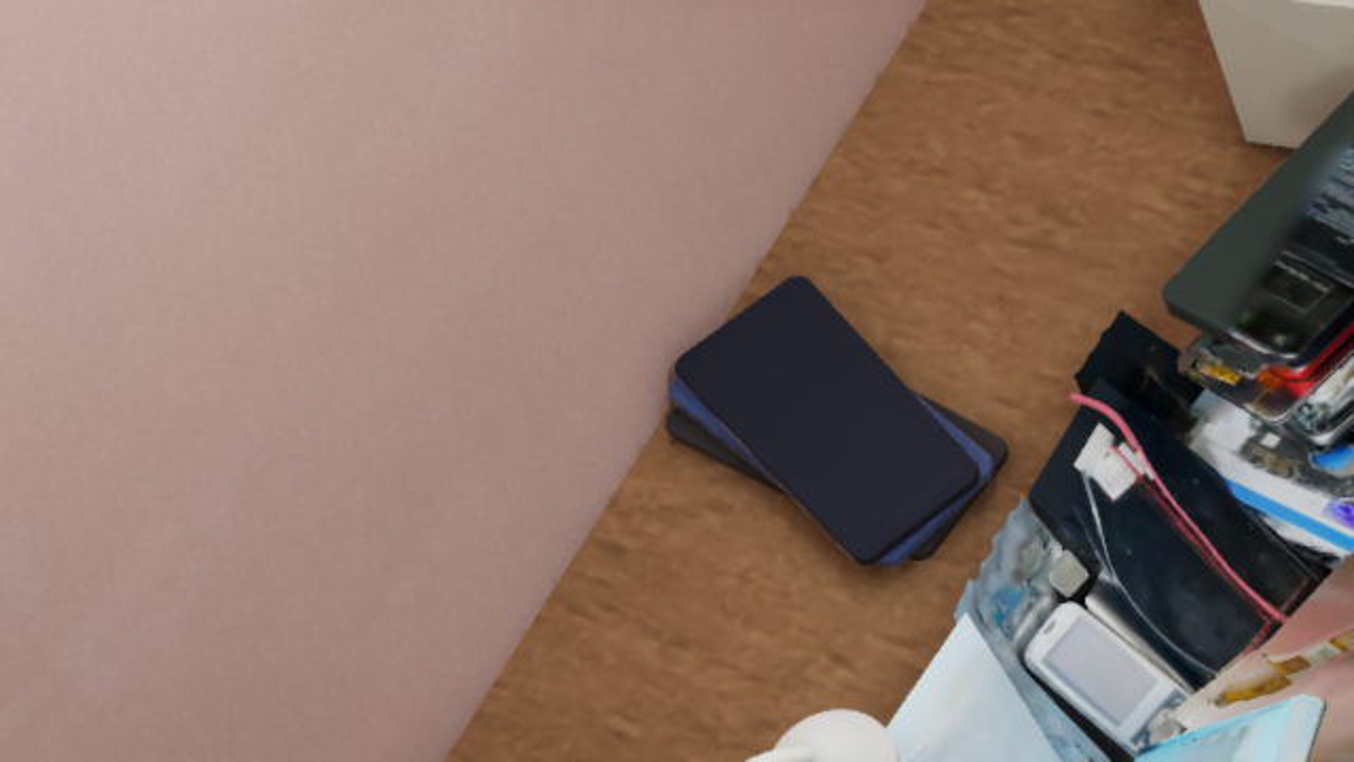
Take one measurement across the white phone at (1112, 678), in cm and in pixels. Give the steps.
True size ≈ 3.7 cm
Edges: (1084, 715), (1135, 650)
Apparent size = √((1135 − 1084)² + (715 − 650)²) = 83 px
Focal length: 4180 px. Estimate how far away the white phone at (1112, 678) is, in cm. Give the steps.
Depth = focal length × true size ÷ apparent size = 4180 × 3.7 ÷ 83 = 186.3 cm
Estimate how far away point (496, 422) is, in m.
1.968
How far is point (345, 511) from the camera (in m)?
1.889
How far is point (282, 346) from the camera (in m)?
1.816
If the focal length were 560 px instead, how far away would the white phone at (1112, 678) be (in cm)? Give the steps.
Depth = focal length × true size ÷ apparent size = 560 × 3.7 ÷ 83 = 25.0 cm
